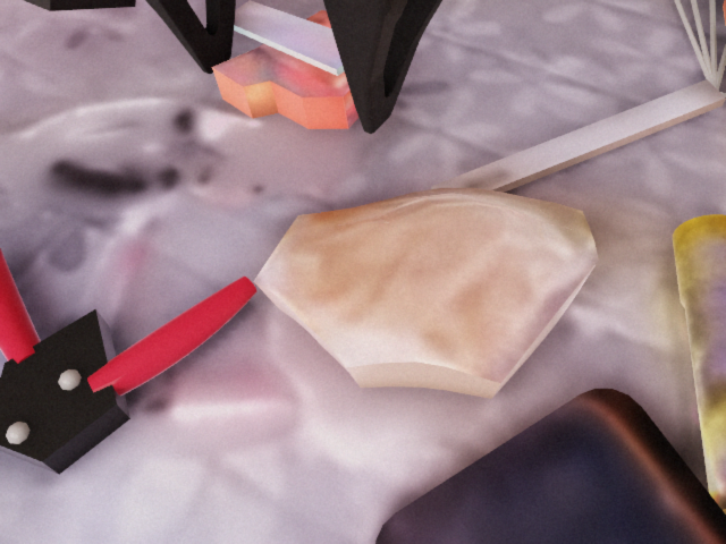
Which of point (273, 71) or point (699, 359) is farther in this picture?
point (273, 71)

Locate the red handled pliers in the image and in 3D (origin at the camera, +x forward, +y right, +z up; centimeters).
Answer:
[78, 373], at (22.6, -8.6, -3.1)

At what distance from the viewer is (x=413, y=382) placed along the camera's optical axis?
0.222 m

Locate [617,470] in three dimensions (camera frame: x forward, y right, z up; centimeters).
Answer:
(19.3, 6.6, -5.2)

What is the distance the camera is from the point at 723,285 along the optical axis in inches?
8.38

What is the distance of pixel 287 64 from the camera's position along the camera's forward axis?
0.286m

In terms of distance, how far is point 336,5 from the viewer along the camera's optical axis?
0.208 m

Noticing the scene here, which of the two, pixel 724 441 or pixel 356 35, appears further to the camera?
pixel 356 35

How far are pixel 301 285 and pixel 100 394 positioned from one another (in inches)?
2.68

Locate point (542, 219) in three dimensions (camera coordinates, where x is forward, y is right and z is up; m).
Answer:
(0.224, 0.054, 0.016)

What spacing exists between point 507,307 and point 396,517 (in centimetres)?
6.4

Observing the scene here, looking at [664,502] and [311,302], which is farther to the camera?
[311,302]

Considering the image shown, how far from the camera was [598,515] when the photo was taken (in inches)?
7.39

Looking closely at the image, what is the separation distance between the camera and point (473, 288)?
20.8cm

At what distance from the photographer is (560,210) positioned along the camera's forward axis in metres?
0.230

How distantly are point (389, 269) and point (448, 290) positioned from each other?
1.9 centimetres

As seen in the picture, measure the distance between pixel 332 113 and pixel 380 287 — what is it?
9.5 centimetres

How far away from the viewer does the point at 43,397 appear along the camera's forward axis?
224mm
